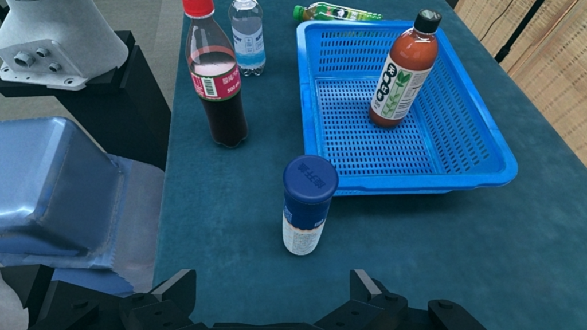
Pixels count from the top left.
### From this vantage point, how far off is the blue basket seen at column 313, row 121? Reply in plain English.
Somewhere near 37.7 centimetres.

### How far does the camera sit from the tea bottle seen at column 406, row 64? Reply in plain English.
Estimated at 38.9 centimetres.

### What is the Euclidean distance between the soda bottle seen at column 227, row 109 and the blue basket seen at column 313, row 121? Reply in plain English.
Just about 12.5 centimetres.

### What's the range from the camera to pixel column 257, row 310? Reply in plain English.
Close to 34.5 centimetres.

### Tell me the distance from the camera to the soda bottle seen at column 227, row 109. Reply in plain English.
The camera is 39.6 centimetres from the soda bottle seen at column 227, row 109.

